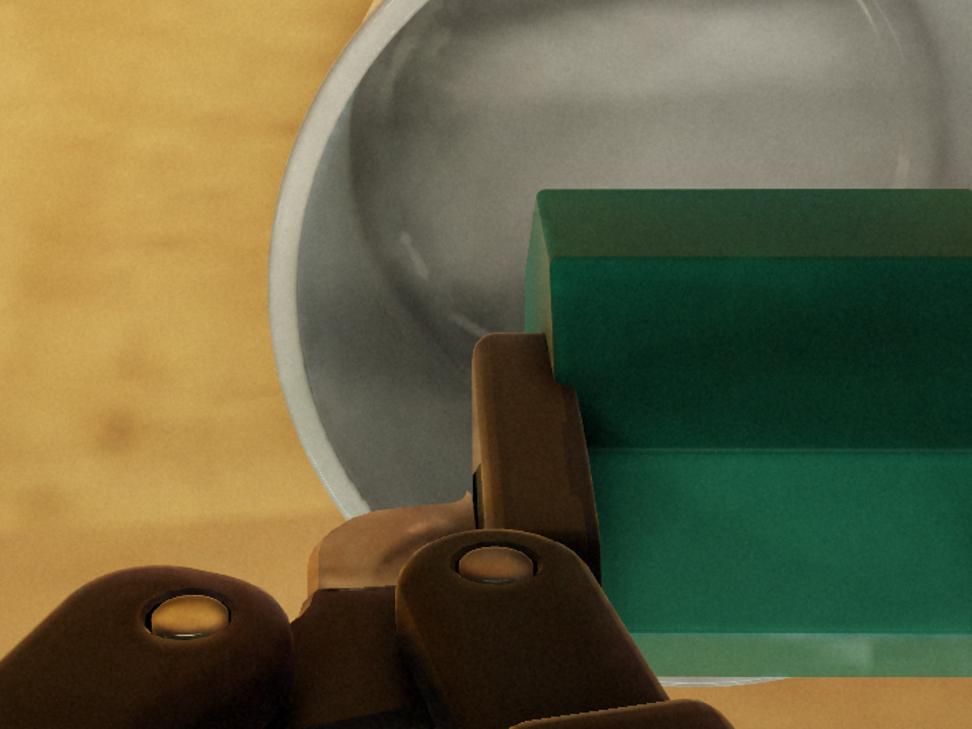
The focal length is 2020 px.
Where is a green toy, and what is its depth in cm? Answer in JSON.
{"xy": [785, 476], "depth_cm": 15.1}
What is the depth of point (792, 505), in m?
0.15
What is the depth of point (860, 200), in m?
0.17
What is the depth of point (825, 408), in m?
0.15
